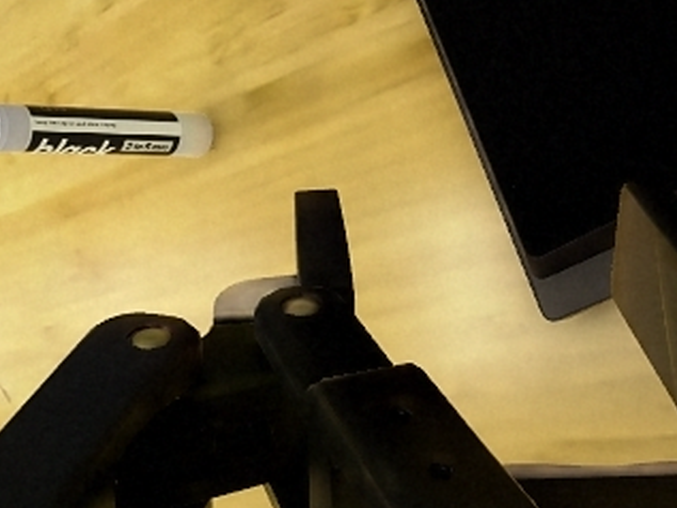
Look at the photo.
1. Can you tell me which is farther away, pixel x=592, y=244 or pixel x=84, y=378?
pixel x=592, y=244
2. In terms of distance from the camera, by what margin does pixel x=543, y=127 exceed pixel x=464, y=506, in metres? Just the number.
0.190
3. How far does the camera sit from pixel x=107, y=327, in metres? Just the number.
0.121
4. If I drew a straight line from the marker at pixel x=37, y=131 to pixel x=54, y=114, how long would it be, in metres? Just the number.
0.010
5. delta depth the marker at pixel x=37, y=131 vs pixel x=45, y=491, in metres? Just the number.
0.245
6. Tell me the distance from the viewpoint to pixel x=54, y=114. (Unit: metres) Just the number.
0.346
